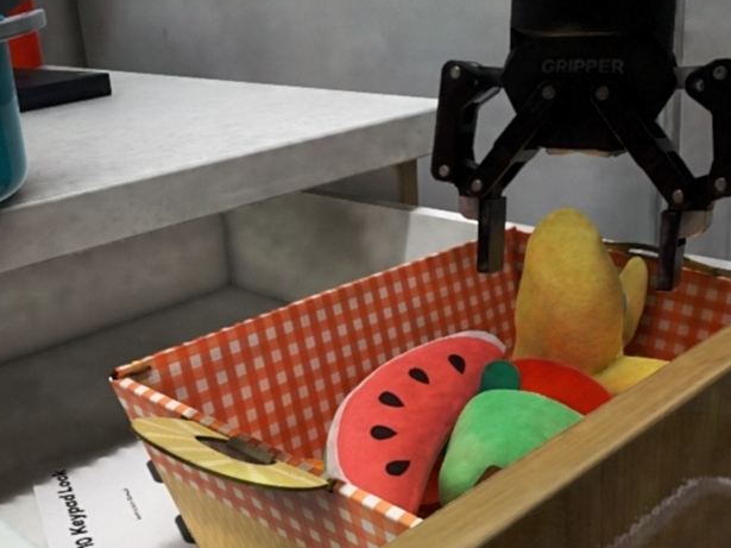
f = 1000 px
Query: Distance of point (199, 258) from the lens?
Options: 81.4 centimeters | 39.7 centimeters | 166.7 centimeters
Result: 81.4 centimeters
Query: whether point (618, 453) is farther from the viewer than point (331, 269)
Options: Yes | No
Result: No
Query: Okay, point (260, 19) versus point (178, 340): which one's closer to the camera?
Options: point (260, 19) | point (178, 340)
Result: point (178, 340)
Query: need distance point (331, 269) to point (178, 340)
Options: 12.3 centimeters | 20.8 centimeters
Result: 12.3 centimeters
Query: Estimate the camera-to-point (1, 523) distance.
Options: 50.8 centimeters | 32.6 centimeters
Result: 32.6 centimeters
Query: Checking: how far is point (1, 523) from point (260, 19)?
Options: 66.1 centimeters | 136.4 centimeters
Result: 66.1 centimeters
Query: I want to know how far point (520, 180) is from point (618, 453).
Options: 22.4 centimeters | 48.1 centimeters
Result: 48.1 centimeters
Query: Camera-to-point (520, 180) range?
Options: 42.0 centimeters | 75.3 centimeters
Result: 75.3 centimeters
